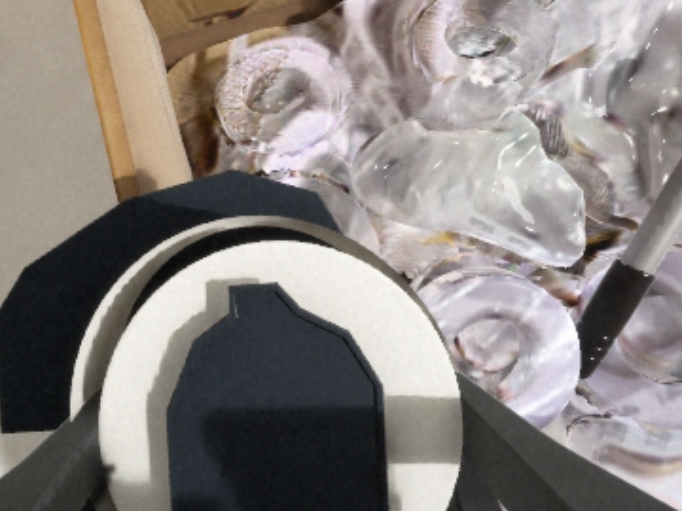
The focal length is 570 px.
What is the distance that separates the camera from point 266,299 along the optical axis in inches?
3.48

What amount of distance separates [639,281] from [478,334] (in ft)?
0.206

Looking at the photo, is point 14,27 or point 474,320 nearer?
point 474,320

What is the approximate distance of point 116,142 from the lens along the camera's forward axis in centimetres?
14.6

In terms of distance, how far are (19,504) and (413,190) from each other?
202mm

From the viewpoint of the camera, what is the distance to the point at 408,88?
0.273 meters

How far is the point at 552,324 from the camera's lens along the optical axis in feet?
0.759

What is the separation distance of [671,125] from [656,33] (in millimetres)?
38

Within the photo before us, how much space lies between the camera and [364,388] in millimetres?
91

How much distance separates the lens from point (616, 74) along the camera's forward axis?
9.71 inches

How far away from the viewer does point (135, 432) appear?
9.0 centimetres

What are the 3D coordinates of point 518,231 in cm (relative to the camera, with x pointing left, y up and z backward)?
(-6.5, 1.0, -22.9)

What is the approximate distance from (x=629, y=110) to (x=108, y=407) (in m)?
0.232

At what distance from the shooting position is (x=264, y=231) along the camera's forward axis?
12.5 cm

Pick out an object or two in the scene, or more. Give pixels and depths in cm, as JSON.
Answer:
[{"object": "black holder", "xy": [245, 493], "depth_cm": 8.8}, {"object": "translucent roll", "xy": [237, 84], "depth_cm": 28.0}]

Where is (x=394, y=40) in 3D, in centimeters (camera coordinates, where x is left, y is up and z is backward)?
(-2.5, 10.7, -27.9)
